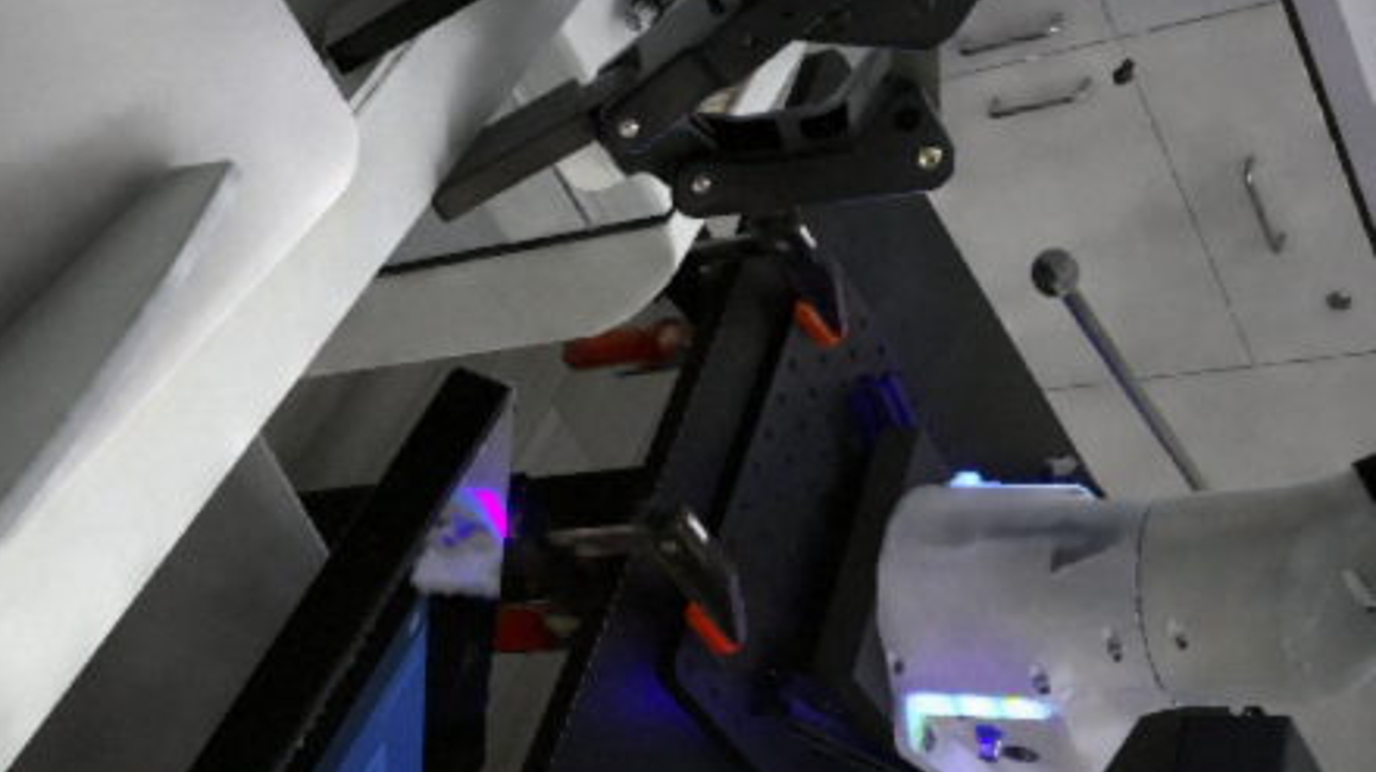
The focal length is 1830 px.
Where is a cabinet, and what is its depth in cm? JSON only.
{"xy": [1290, 210], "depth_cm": 188.2}
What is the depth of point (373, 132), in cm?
35.8
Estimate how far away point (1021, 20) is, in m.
1.860
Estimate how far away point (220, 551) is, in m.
0.421
